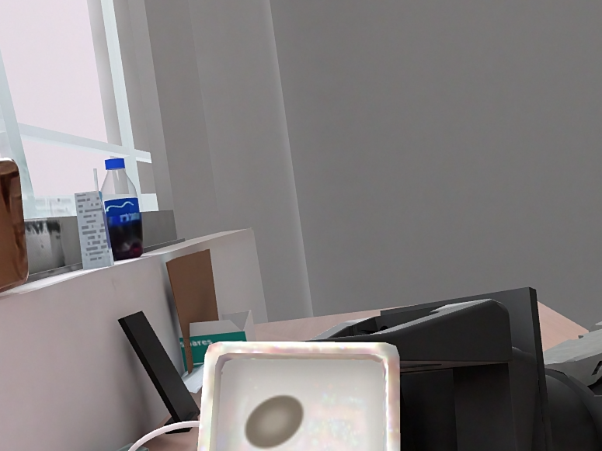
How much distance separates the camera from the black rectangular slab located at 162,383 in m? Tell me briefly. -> Depth: 0.826 m.
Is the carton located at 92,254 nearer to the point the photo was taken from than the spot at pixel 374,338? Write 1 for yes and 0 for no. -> 0
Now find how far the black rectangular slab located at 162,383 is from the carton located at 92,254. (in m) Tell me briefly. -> Just about 0.189 m.
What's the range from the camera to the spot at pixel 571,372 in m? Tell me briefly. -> It's roughly 0.306 m from the lens.
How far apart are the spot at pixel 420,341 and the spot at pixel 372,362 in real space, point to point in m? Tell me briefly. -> My estimate is 0.049 m.
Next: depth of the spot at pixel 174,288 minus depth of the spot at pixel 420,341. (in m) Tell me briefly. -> Depth difference is 0.810 m.
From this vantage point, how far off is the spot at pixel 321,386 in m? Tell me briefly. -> Close to 0.141 m.
